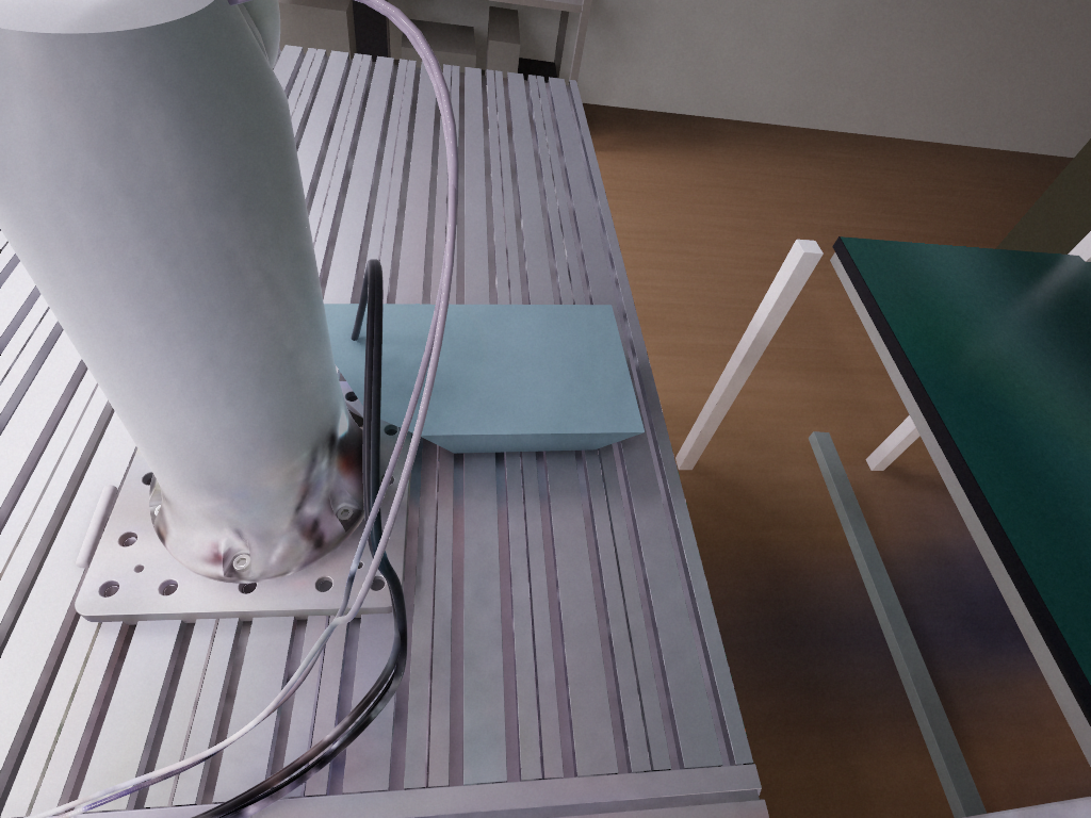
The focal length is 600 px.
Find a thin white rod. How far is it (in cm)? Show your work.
Location: (108, 492)
Opposite edges: (81, 567), (112, 485)
Size in pixels = √((112 − 81)² + (567 − 485)²) = 88 px
Real size ≈ 7.0 cm
Distance = focal length × real size / size in pixels = 600 × 7.0 / 88 = 47.7 cm
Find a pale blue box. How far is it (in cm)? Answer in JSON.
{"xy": [481, 389], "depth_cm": 57.3}
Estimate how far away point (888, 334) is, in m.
0.946
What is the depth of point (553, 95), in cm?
111.5
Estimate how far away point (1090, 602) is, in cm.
67.6
